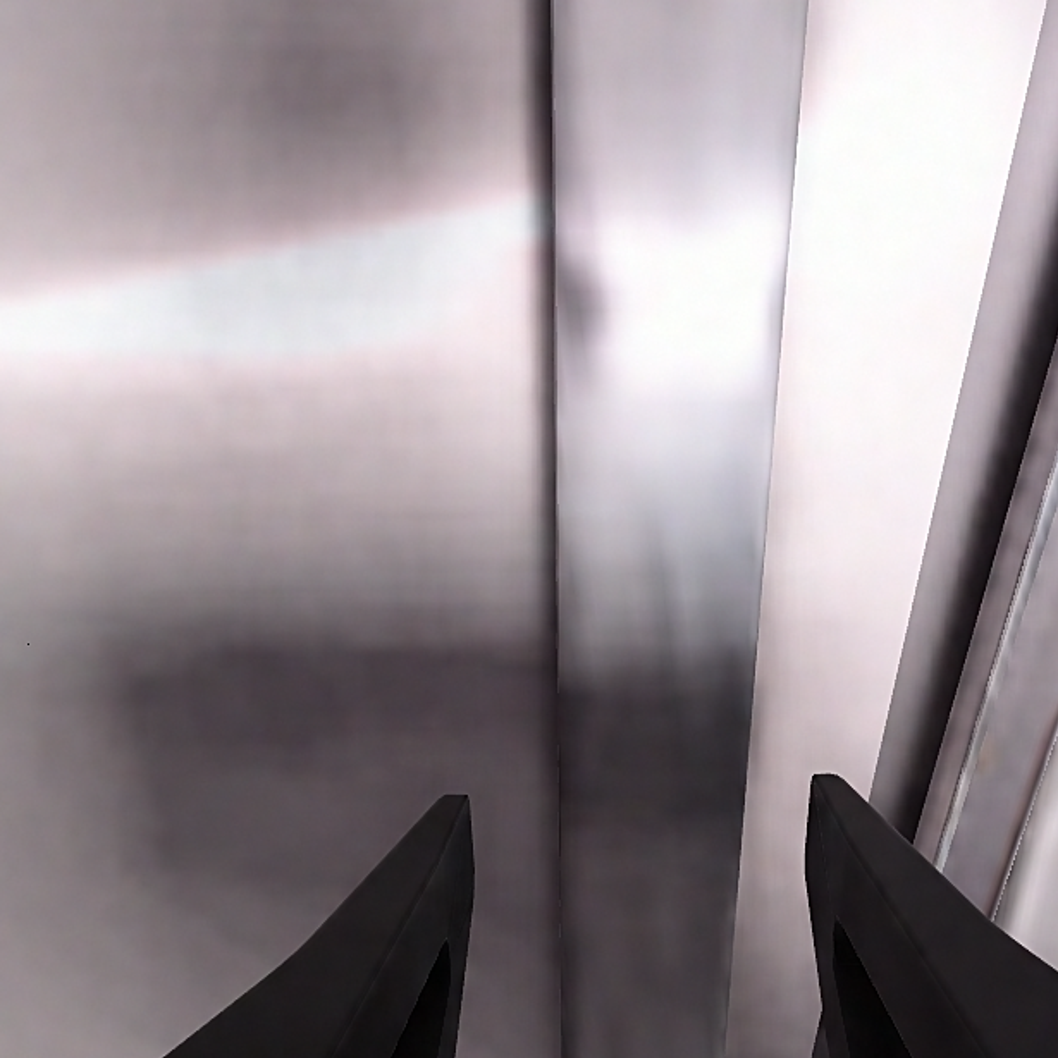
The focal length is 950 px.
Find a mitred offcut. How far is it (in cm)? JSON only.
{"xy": [663, 566], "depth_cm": 10.6}
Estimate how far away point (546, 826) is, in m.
0.133
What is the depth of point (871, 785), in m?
0.130
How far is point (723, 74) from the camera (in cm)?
8.8
